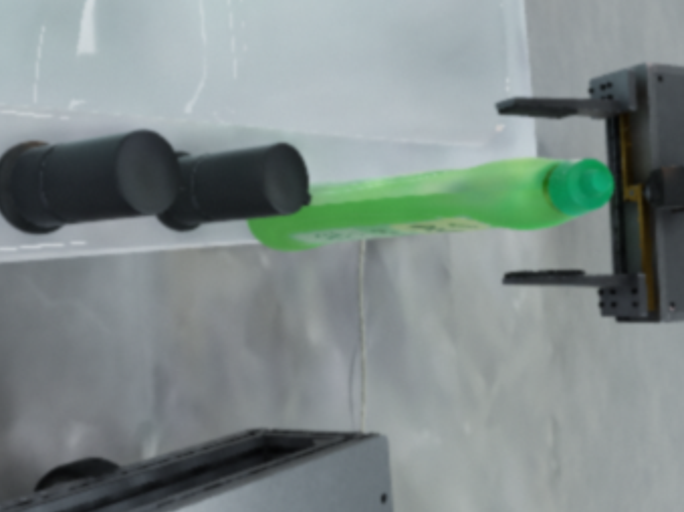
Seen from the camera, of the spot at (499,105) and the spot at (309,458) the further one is the spot at (309,458).
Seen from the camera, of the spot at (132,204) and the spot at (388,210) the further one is the spot at (388,210).
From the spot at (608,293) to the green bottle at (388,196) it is 17 centimeters.
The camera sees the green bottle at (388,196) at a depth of 56 centimeters.
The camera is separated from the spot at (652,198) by 58 centimeters.
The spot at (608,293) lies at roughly 62 centimeters from the camera.
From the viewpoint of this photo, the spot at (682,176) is 57 centimeters away.
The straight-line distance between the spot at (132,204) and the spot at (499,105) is 24 centimeters.
